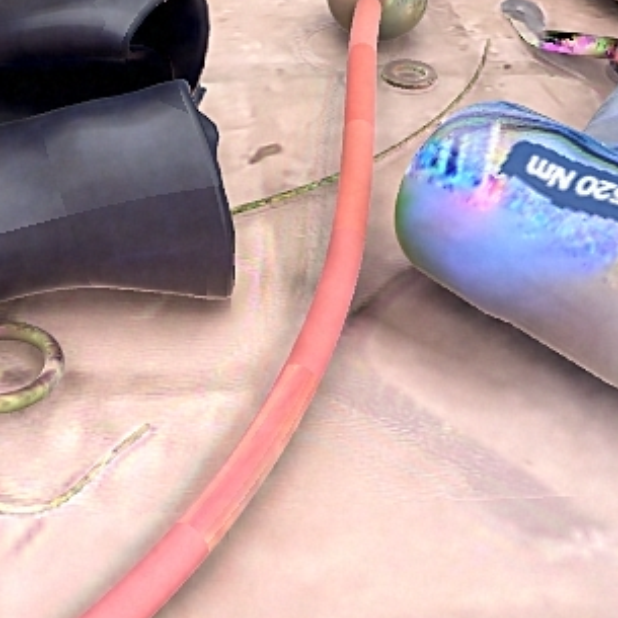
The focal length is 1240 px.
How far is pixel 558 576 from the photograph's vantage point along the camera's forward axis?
332mm

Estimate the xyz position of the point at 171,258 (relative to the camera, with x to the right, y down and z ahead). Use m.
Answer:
(-0.042, -0.016, 0.379)

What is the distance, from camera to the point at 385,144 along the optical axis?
1.643 ft

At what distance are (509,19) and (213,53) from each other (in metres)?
0.149

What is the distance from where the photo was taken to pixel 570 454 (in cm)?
36.7

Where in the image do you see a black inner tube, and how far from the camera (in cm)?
(29,165), 36.8 cm

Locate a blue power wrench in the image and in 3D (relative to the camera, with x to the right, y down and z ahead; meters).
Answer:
[544,246], at (0.068, -0.018, 0.361)

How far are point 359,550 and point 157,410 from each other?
0.076 m

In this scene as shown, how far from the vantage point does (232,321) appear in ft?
1.332

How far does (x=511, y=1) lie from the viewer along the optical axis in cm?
61.6

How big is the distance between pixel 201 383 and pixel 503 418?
9.1 centimetres

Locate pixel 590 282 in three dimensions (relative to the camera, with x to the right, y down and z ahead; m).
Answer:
(0.079, -0.008, 0.352)

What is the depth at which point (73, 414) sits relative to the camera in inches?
14.46

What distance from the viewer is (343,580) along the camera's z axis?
1.070 feet

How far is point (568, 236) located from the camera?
35.7cm
